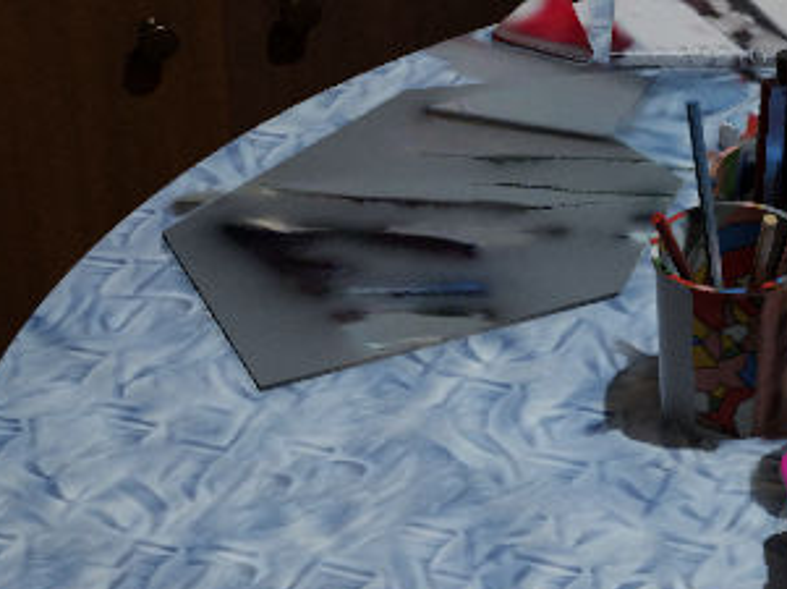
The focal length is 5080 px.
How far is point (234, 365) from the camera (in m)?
3.064
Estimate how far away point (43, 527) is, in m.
2.940
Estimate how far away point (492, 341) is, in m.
3.073
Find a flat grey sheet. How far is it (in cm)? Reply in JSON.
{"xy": [430, 208], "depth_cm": 318.4}
